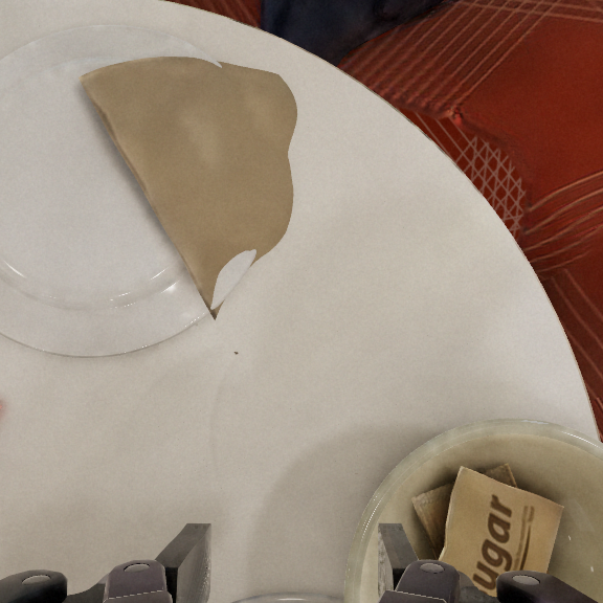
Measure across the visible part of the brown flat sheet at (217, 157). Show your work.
Actual span ≈ 9.5 cm
Edges: (146, 198), (297, 113)
Apparent span = √((297 - 146)² + (198 - 113)²) = 173 px
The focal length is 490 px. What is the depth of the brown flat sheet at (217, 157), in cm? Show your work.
Depth = focal length · actual span / apparent span = 490 · 9.5 / 173 = 26.9 cm
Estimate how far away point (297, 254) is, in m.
0.262
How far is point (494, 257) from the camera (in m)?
0.261
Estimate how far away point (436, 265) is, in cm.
26.1
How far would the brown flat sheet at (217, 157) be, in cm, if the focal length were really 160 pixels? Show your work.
Depth = focal length · actual span / apparent span = 160 · 9.5 / 173 = 8.8 cm
